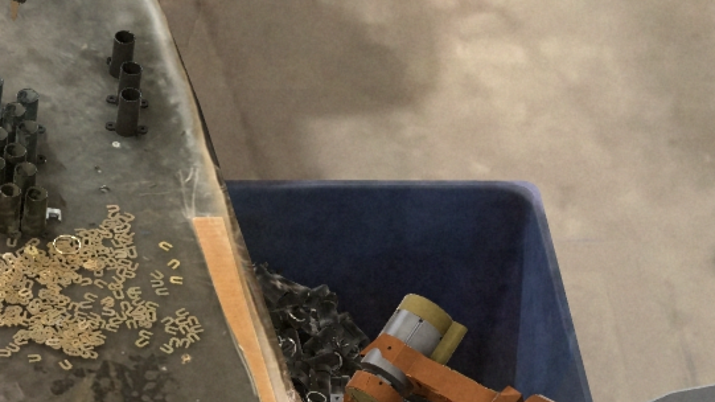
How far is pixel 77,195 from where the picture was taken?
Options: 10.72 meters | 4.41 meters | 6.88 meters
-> 4.41 meters
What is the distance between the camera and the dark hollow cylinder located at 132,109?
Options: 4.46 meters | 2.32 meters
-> 4.46 meters
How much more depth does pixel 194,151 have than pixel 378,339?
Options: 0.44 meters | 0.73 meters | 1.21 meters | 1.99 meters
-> 0.73 meters
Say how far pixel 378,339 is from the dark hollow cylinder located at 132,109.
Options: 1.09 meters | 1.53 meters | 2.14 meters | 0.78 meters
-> 0.78 meters
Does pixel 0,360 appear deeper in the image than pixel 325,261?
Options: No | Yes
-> No
